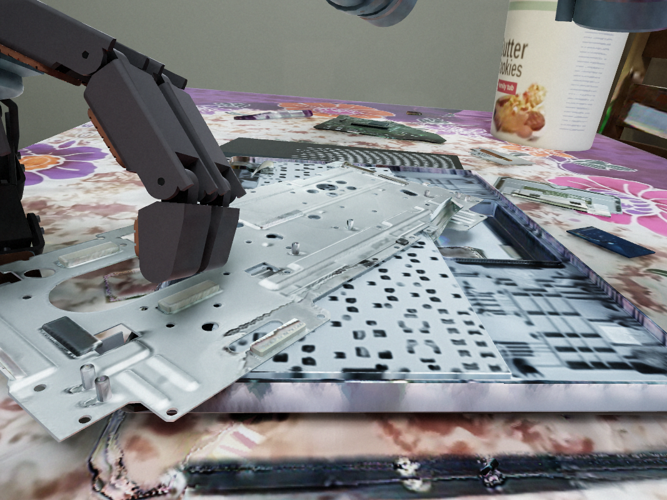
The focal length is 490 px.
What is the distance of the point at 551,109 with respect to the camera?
674 millimetres

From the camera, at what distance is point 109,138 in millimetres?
158

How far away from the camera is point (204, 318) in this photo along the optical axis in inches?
7.62

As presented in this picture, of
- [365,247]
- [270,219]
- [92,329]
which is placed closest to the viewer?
[92,329]

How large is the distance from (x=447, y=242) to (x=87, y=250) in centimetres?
21.0

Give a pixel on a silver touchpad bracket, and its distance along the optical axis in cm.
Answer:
(547, 189), 49.0 cm

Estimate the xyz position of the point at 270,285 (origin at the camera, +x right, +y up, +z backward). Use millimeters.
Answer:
(-27, -16, -219)

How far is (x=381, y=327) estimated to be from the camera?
0.647 feet

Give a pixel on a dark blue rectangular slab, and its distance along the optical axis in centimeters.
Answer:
[612,245], 35.7 centimeters

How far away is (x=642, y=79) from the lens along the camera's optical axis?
33.56 inches

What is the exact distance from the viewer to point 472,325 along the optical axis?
203mm

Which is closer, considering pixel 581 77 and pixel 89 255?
pixel 89 255

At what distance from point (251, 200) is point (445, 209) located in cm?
12.2

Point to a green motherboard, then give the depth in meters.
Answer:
[332, 125], 0.719 meters

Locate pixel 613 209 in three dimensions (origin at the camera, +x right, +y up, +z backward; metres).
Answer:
(0.261, 0.038, -0.446)

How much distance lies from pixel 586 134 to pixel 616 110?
0.822 ft

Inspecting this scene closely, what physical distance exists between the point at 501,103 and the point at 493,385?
0.652m

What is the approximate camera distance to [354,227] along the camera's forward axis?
0.290 meters

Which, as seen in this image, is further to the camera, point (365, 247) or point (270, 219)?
point (270, 219)

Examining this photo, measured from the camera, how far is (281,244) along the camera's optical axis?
26.0cm
